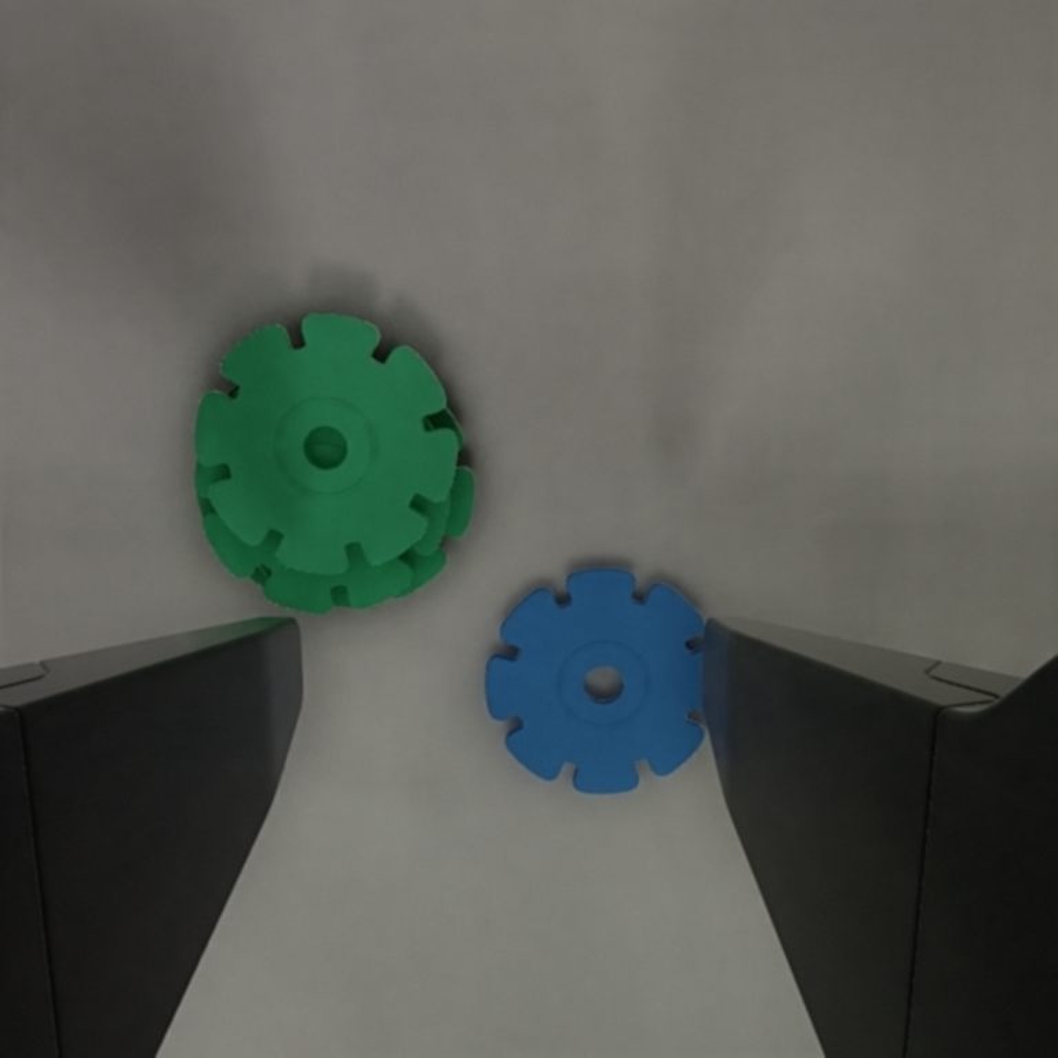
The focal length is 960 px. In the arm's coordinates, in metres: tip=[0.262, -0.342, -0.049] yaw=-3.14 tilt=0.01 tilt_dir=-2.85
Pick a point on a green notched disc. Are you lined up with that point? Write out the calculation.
Green notched disc: pixel (256, 431)
Where the gripper would land: (506, 607)
Offset right in the picture ≈ -0.031 m
Offset up in the picture ≈ 0.025 m
Picture right, in the arm's axes = (cos(yaw), sin(yaw)) = (cos(-3.14), sin(-3.14)) = (-1.000, -0.002)
Picture up, in the arm's axes = (-sin(yaw), cos(yaw)) = (0.002, -1.000)
Move = offset right × picture right + offset up × picture up = -0.031 × (-1.000, -0.002) + 0.025 × (0.002, -1.000) = (0.031, -0.025) m
New position = tip + move = (0.262, -0.342) + (0.031, -0.025) = (0.293, -0.367) m
Distance to move = √(0.031² + (-0.025)²) = 0.040 m
Lined up (within 0.02 m)? 0.040 ≥ 0.02, so no
